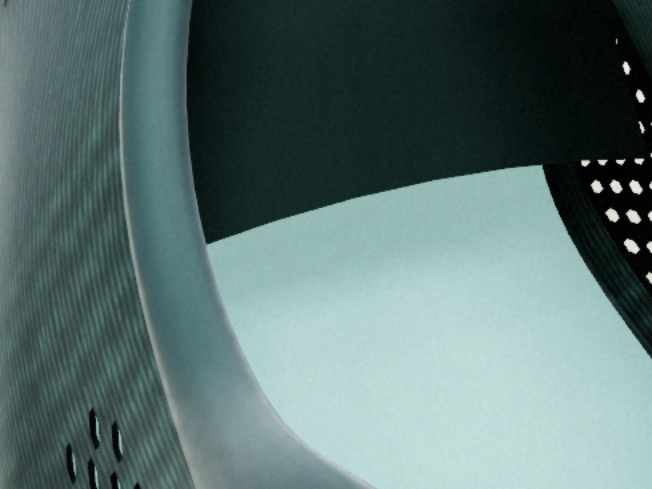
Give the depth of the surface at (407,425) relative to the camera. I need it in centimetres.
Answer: About 11.1 cm
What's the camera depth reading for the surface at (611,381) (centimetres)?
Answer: About 11.3 cm
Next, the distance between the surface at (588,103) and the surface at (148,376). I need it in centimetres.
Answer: About 6.2 cm
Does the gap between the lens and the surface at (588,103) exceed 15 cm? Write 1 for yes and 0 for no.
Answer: 0
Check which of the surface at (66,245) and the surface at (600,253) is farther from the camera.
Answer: The surface at (600,253)
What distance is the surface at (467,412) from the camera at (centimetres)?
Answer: About 11.2 cm
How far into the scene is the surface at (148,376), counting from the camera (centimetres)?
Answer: About 6.3 cm
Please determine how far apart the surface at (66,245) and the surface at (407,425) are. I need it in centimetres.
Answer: About 4.8 cm
